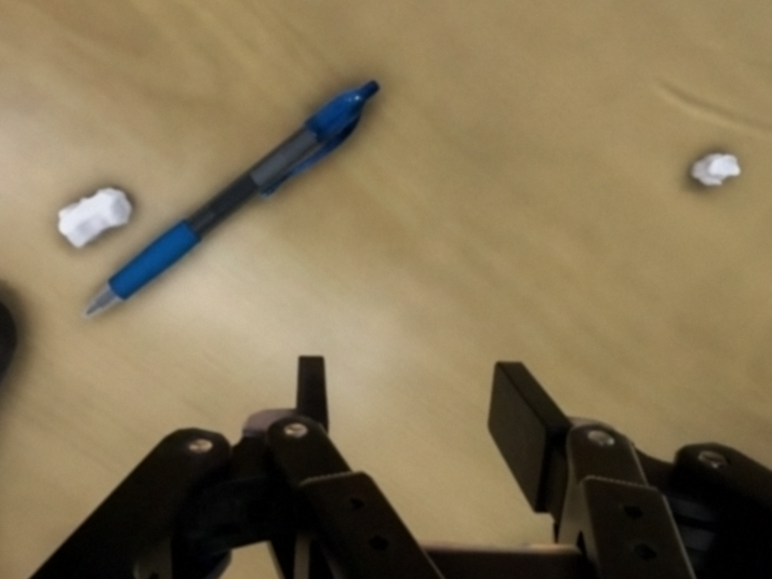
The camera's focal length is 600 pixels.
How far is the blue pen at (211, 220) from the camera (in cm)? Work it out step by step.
True size ≈ 14.2 cm
Endpoints: (88, 319), (379, 87)
Size in the image = sqrt((379 - 88)^2 + (319 - 87)^2) = 372 px
Depth = focal length * true size / size in the image = 600 * 14.2 / 372 = 22.9 cm
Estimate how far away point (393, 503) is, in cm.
27.2
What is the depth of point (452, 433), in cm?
26.2
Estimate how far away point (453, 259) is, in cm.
24.2
